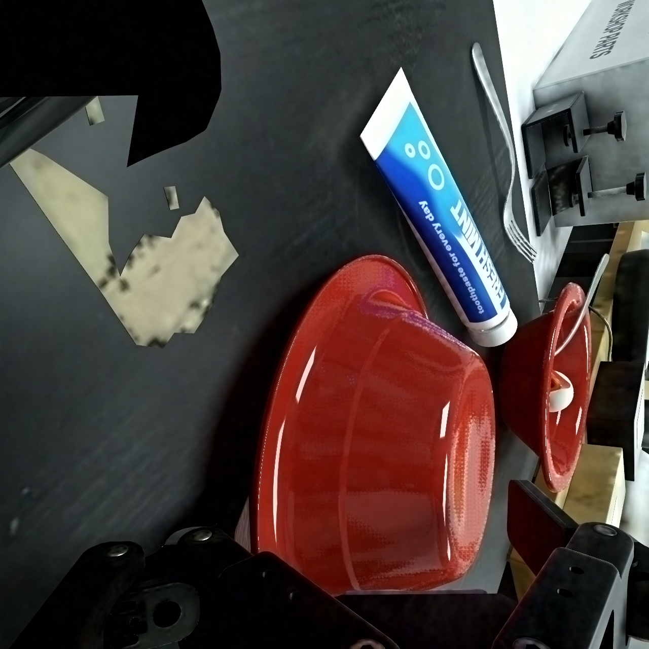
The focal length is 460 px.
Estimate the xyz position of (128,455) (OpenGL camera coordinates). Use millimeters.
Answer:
(-59, -39, -138)

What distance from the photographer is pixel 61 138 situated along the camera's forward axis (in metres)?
0.119

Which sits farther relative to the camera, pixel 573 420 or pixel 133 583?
pixel 573 420

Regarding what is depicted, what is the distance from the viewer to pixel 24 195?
0.113 m

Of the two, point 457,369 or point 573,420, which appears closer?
point 457,369

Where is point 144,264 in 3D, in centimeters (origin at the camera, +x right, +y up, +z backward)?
(-5.4, 1.8, -13.8)

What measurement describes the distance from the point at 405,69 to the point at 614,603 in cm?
25.2

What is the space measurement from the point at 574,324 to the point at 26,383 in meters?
0.449

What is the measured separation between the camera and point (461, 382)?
0.579ft

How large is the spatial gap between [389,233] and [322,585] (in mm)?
168

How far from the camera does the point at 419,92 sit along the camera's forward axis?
10.36 inches

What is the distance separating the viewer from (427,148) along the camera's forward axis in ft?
0.750

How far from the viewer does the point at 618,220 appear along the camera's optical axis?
2.672 feet

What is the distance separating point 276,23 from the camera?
17.5cm

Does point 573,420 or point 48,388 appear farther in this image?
point 573,420

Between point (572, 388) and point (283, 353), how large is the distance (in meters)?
0.367

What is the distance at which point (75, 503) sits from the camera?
0.416ft

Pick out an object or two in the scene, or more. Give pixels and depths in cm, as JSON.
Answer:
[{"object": "white cap", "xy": [502, 331], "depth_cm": 30.6}, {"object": "red bowl", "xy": [348, 445], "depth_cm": 15.9}, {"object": "black desk clamp", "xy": [567, 189], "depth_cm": 78.8}, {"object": "toothpaste tube", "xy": [408, 174], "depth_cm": 22.0}, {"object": "metal fork", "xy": [508, 218], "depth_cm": 38.9}]
